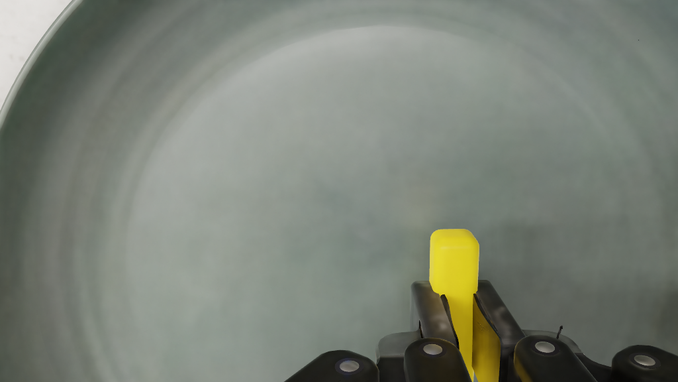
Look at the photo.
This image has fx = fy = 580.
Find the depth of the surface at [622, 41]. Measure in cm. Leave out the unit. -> 17.5
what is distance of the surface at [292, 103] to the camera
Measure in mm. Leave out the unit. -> 188
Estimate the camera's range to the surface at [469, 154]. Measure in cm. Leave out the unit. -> 19.1
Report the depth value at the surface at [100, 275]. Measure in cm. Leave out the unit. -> 20.2
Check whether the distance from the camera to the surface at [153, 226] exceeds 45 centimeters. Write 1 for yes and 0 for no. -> 0
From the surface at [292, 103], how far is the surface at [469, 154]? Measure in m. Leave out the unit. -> 0.060
